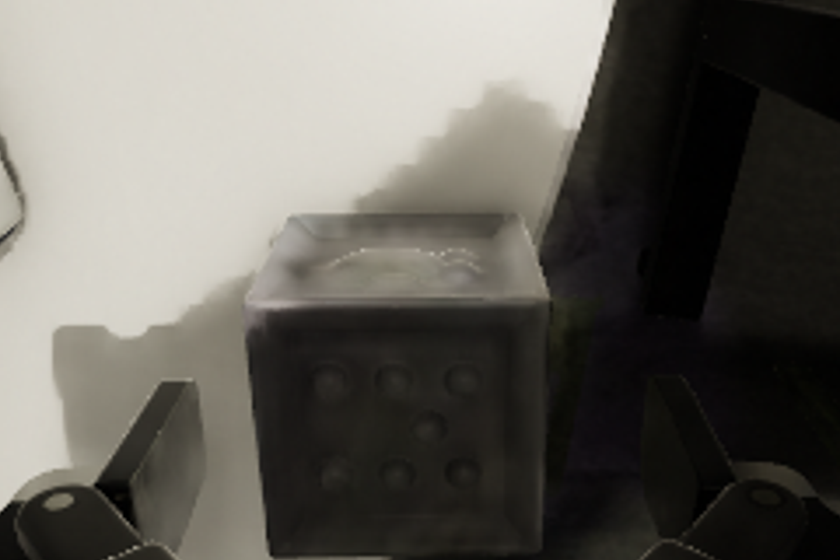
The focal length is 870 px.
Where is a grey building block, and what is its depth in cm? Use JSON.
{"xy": [393, 449], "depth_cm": 16.4}
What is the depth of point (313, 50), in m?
0.185
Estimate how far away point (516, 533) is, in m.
0.170
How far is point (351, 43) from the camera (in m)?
0.184
